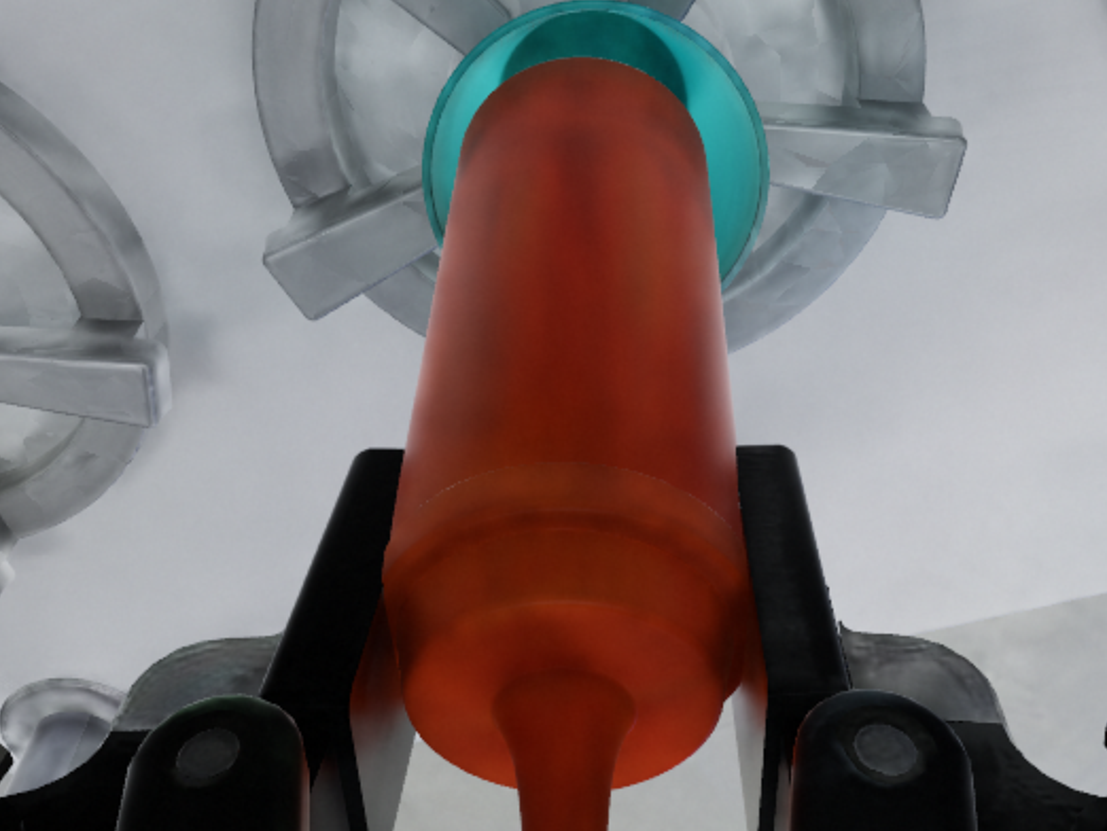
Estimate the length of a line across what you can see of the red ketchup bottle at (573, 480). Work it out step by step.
Physical size ≈ 3.1 cm
Edges: (396, 495), (735, 467)
Size in the image = √((735 − 396)² + (495 − 467)²) = 340 px
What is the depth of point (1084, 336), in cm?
28.1
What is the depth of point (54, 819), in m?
0.08
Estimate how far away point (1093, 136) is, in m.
0.25
